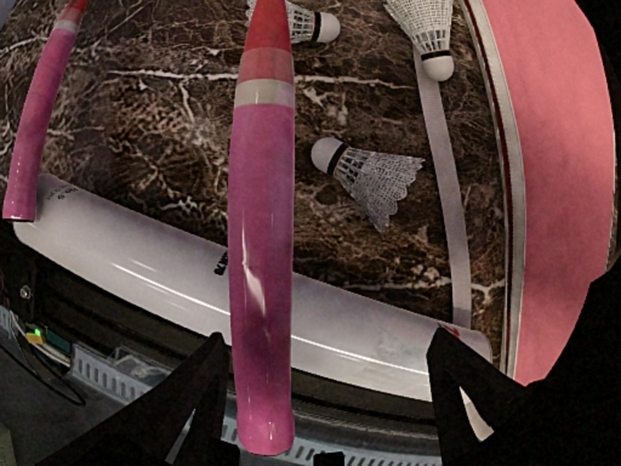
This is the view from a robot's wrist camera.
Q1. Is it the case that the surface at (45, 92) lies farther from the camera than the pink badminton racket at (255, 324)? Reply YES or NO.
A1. YES

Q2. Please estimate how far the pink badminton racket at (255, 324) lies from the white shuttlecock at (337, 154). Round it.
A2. 0.14 meters

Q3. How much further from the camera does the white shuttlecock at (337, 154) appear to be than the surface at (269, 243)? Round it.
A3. 0.10 meters

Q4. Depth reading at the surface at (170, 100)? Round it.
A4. 0.24 meters

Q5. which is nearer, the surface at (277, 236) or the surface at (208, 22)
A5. The surface at (277, 236)

